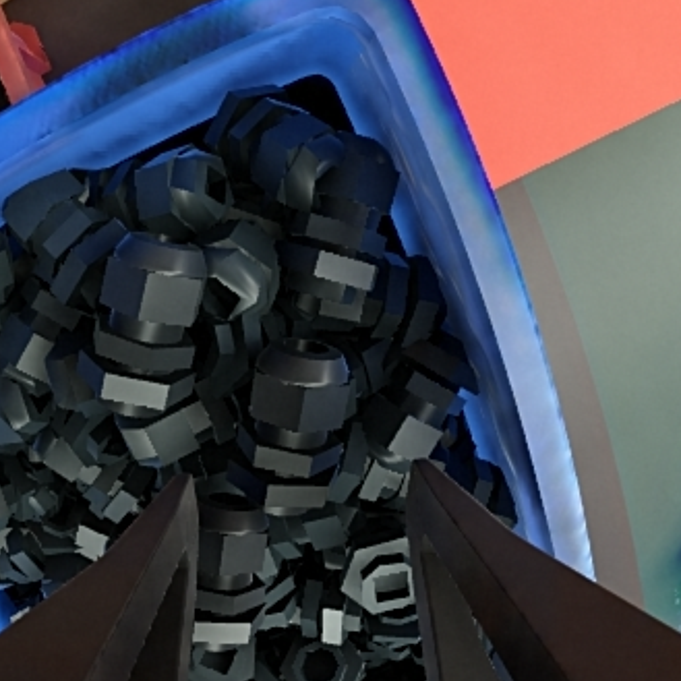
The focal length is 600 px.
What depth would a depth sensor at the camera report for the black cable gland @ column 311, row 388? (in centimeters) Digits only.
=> 10.7
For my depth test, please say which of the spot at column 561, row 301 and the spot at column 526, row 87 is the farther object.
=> spot at column 561, row 301
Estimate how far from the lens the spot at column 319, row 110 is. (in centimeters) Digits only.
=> 13.4
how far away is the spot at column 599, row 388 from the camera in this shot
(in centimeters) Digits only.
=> 28.3
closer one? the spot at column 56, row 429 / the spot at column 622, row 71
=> spot at column 56, row 429
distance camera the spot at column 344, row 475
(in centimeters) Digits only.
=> 13.3
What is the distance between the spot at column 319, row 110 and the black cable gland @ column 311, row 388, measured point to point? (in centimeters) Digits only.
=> 6.9
